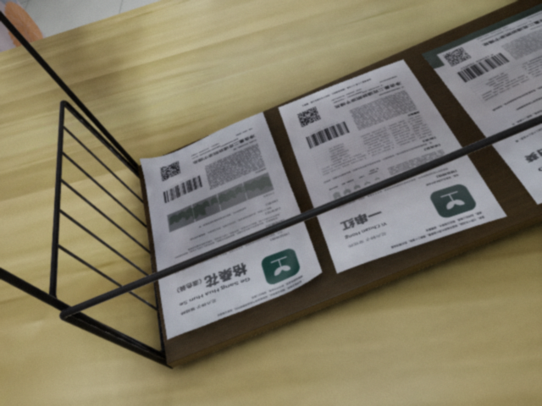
How far is the spot at column 81, row 218 from where the picture was taken? (Unit: cm) No need to be exact.
=> 44 centimetres
If I'm looking through this camera, how far away is the rack near column 473, row 140? (Unit: cm) No need to be exact.
=> 34 centimetres
Estimate depth: the spot at column 452, row 217. (Unit: cm) No need to be exact.
=> 31 centimetres
